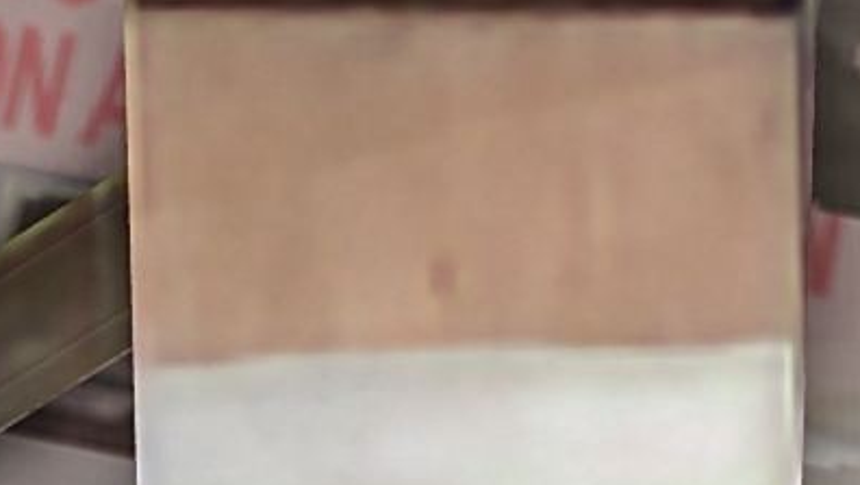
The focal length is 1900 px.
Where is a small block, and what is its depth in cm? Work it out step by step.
Position in the image: (552, 270)
Opposite edges: (130, 272), (807, 262)
Size in pixels = sqrt((807 - 130)^2 + (272 - 262)^2) = 677 px
Real size ≈ 7.1 cm
Distance from the camera = focal length * real size / size in pixels = 1900 * 7.1 / 677 = 19.9 cm
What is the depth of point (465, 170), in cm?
20.0
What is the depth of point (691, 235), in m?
0.201
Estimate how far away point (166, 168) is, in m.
0.199
